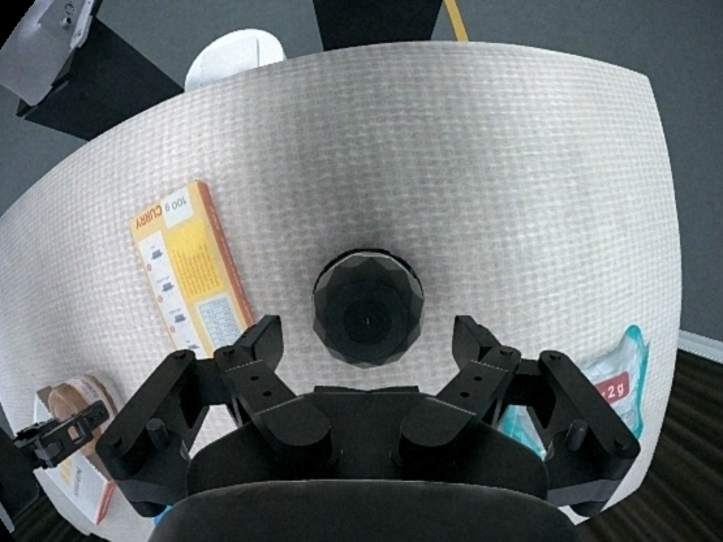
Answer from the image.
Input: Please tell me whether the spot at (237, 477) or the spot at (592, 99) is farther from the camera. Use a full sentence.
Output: From the camera's viewpoint, the farther of the spot at (237, 477) and the spot at (592, 99) is the spot at (592, 99).
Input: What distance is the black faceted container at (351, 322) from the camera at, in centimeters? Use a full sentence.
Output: Seen from the camera, the black faceted container at (351, 322) lies at a depth of 16.4cm.
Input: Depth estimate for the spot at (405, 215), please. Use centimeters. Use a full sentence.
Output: From the lens, the spot at (405, 215) is about 23.2cm away.
